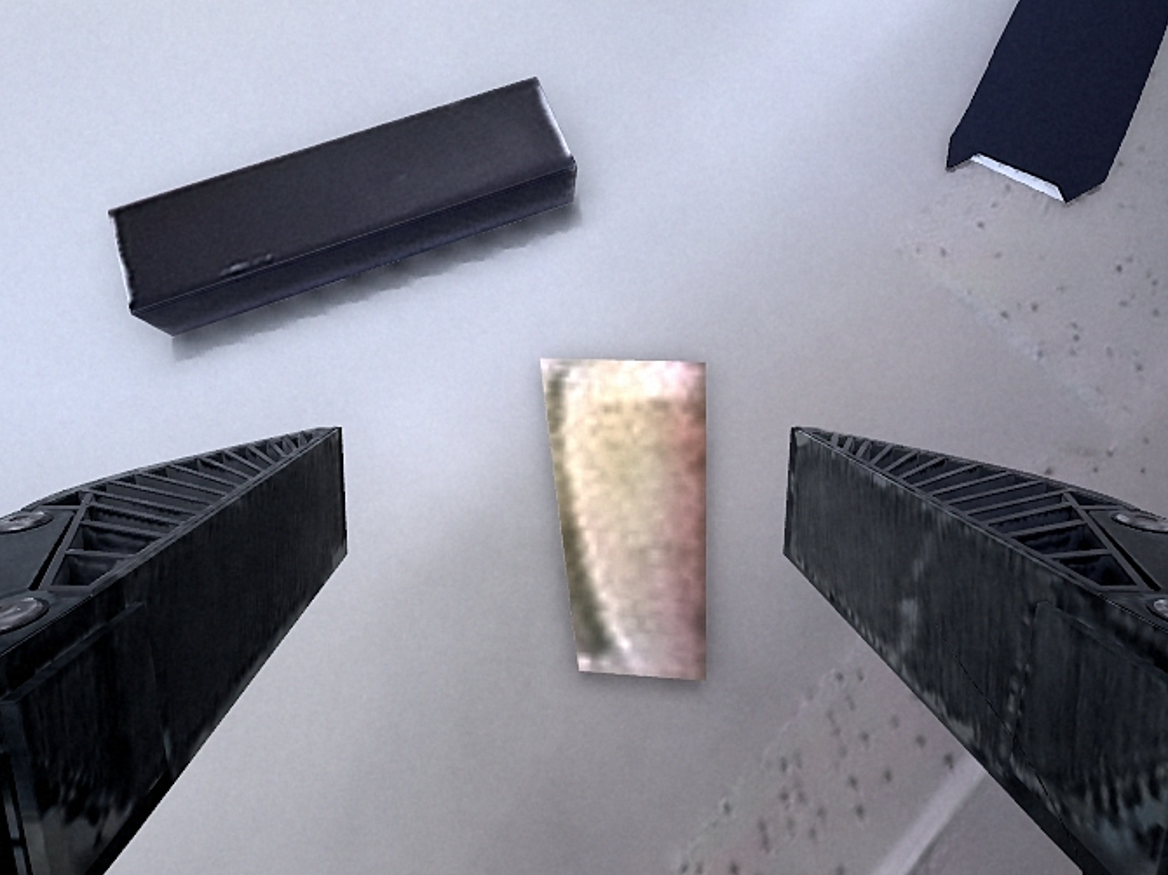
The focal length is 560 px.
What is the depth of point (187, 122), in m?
0.225
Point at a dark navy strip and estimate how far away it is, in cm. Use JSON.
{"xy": [1106, 11], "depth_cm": 23.9}
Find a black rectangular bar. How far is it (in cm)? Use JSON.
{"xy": [447, 189], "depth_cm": 19.4}
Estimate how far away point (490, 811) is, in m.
0.170
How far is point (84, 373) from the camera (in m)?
0.201
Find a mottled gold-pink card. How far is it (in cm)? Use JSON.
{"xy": [656, 579], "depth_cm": 18.2}
